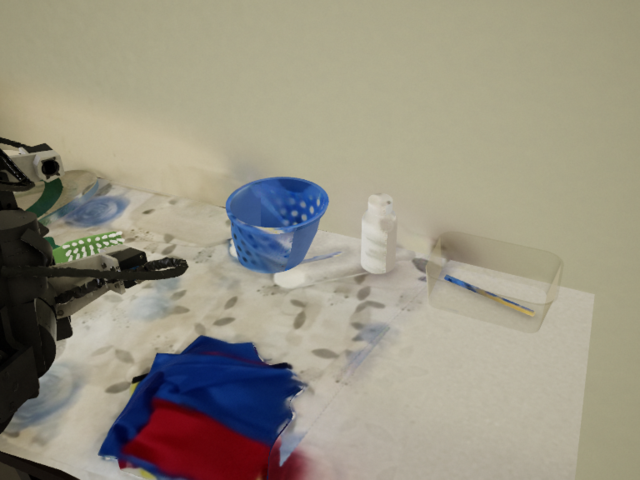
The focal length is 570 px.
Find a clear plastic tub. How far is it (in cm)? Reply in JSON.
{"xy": [527, 270], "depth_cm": 72.5}
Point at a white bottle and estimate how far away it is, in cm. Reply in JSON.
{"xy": [381, 238], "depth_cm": 72.4}
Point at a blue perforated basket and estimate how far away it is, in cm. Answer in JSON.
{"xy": [264, 212], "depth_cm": 83.5}
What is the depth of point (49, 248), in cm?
42.8
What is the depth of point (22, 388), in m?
0.396
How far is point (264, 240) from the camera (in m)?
0.728
